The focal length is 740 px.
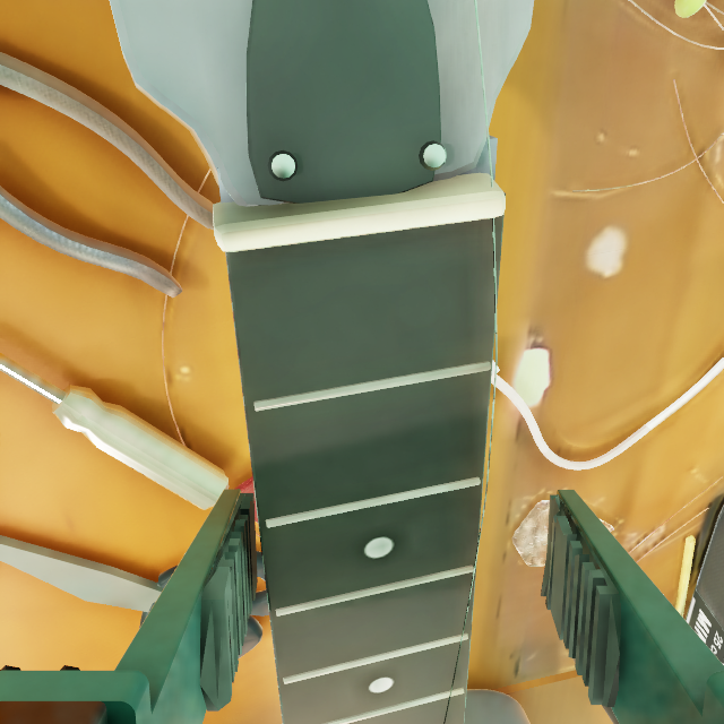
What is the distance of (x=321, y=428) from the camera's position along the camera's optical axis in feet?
0.457

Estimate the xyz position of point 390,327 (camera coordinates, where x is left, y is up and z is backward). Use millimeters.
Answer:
(-5, 6, -130)

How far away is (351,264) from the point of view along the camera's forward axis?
12.1 cm

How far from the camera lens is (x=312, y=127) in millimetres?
112

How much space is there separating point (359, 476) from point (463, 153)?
0.218 feet

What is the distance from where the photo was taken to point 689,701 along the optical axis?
4.06 inches

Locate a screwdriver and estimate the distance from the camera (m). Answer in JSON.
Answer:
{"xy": [160, 459], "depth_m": 0.249}

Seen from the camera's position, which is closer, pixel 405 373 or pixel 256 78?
pixel 256 78

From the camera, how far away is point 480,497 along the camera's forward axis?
0.161m

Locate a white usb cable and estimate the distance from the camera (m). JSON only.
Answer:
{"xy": [684, 397], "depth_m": 0.314}

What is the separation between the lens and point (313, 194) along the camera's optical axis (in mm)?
114

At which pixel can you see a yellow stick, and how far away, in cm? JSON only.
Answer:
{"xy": [682, 583], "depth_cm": 39.0}

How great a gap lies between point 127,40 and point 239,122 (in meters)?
0.019

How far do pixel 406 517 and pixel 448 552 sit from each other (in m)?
0.018

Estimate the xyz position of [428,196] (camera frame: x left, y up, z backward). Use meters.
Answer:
(-0.010, 0.026, -0.116)

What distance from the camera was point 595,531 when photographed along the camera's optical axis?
15.2cm

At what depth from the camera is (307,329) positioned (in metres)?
0.126

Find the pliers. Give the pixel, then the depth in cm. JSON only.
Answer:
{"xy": [22, 78], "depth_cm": 18.1}

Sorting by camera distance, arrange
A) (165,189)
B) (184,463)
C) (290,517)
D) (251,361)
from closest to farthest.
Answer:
(251,361) → (290,517) → (165,189) → (184,463)

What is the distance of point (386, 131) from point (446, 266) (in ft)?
0.083

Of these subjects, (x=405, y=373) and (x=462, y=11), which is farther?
(x=405, y=373)
